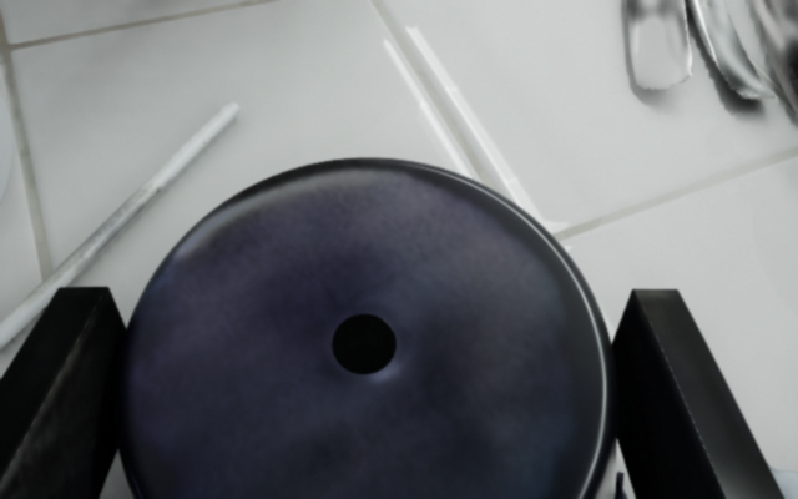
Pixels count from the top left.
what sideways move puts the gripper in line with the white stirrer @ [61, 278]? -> 7.1 centimeters left
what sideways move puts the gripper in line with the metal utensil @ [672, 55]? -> 9.0 centimeters right
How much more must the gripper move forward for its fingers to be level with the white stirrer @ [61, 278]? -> Approximately 2.7 centimeters
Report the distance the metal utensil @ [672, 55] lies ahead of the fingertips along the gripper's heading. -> Approximately 11.3 centimeters
